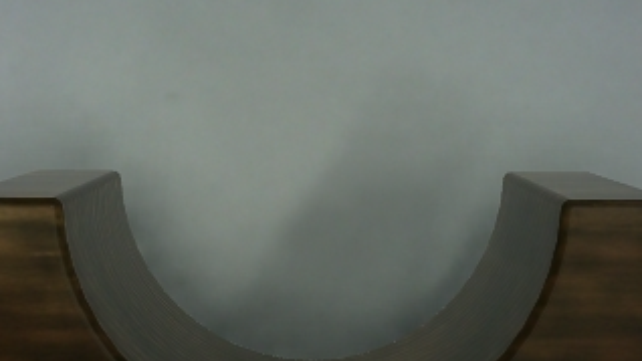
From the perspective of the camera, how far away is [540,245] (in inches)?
3.89

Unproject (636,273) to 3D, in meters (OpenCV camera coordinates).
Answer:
(0.026, 0.008, 0.093)

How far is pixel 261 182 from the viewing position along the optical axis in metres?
0.151

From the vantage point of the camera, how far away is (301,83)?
0.146 meters

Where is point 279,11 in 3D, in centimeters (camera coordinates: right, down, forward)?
(-0.5, -2.1, 14.3)

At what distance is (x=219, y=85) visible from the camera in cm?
14.6

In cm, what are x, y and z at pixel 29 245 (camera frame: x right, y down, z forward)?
(-2.4, 0.5, 9.2)

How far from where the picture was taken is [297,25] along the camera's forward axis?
143 millimetres

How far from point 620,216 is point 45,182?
52 millimetres

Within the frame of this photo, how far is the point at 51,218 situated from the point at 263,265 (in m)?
0.066

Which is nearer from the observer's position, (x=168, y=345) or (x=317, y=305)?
(x=168, y=345)

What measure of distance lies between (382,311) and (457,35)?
4.1cm

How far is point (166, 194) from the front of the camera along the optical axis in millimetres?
151

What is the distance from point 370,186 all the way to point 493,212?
17 mm

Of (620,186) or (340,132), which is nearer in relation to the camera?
(620,186)

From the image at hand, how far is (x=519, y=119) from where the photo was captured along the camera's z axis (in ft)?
0.491

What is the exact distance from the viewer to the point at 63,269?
3.64 inches

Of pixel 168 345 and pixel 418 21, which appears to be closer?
pixel 168 345

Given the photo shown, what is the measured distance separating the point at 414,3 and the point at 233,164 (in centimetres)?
3.2

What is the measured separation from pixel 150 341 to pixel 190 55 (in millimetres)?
51

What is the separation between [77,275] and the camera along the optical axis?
0.094m
